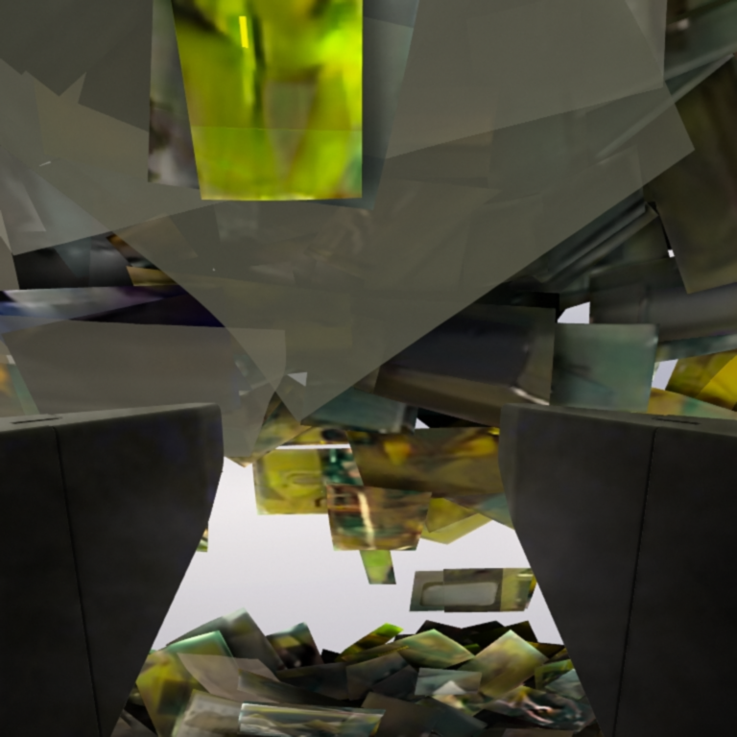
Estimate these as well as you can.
What depth does the camera see the grey-olive flat rectangle at <460, 585> at? (in centimetres)
Around 27.6 cm
What depth does the camera see the point at <88, 692> at? (in centimetres)
Around 7.9 cm
What depth does the camera see the point at <366, 42> at? (in centimetres)
Around 11.3 cm
What depth does the camera see the point at <676, 38> at? (in centimetres)
Around 13.4 cm
What depth does the camera see the point at <313, 699> at? (in centimetres)
Around 25.3 cm
What depth does the camera see the point at <100, 583> at? (in centimetres)
Around 8.1 cm
